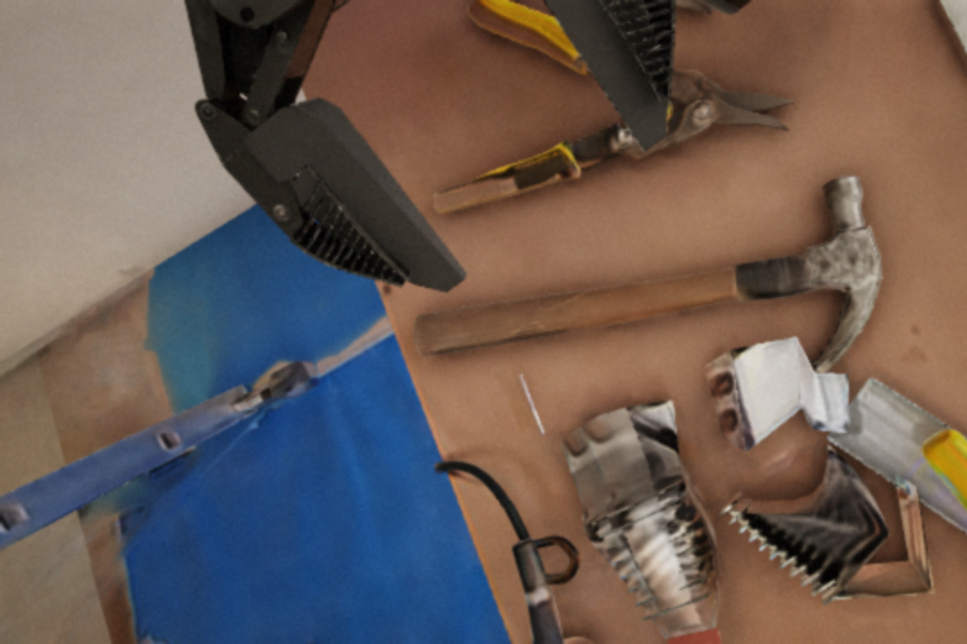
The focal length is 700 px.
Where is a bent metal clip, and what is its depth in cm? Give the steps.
Position in the image: (751, 378)
Endpoints: (714, 404), (848, 379)
Apparent size = √((848 - 714)² + (404 - 379)²) = 136 px
Physical size ≈ 8.0 cm
Depth = focal length × physical size / apparent size = 700 × 8.0 / 136 = 41.2 cm
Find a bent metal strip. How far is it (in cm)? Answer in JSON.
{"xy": [865, 580], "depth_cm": 38.6}
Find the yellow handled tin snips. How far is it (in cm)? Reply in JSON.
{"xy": [708, 111], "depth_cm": 43.6}
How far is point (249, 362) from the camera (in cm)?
143.1
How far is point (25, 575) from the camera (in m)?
1.583
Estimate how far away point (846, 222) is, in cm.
40.8
